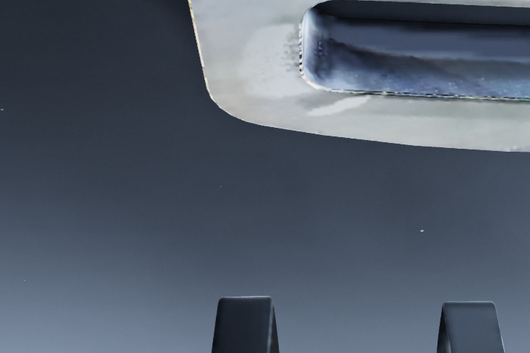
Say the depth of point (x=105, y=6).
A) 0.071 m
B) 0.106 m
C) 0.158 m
C
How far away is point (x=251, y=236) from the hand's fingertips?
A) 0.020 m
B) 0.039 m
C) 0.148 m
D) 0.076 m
C
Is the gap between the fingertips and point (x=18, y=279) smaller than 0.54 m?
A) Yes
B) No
A
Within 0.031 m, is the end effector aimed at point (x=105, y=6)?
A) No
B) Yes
A
